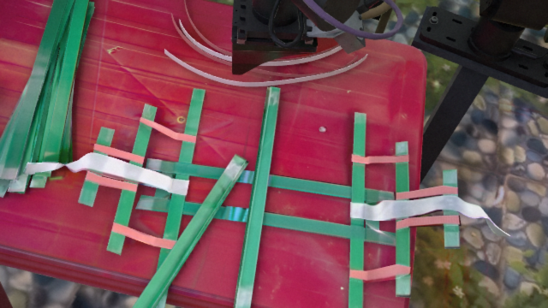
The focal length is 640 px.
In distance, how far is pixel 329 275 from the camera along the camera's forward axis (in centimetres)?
74.5

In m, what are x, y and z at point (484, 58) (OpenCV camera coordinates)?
(0.303, -0.137, 0.922)

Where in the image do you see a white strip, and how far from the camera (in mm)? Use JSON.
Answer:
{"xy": [305, 79], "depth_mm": 883}

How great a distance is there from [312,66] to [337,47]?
1.88 inches

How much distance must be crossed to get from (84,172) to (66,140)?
46 millimetres

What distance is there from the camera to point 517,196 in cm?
144.1

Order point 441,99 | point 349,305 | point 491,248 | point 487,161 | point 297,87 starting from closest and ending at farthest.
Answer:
point 349,305 → point 297,87 → point 441,99 → point 491,248 → point 487,161

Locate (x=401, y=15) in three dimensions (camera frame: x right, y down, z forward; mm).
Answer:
(138, -150, 694)

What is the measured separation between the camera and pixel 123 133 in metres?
0.811

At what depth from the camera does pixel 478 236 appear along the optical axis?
54.16 inches

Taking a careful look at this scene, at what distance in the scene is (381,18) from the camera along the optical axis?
1.271m

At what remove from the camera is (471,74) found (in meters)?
0.973

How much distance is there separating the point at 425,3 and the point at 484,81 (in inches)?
32.67

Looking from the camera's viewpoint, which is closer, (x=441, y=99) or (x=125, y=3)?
(x=125, y=3)

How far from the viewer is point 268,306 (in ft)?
2.350

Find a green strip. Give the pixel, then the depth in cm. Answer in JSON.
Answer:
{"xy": [23, 131], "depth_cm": 77.7}

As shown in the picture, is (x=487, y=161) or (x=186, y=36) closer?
(x=186, y=36)

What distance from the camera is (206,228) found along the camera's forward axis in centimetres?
75.7

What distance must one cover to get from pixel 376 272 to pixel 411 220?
7.4 centimetres
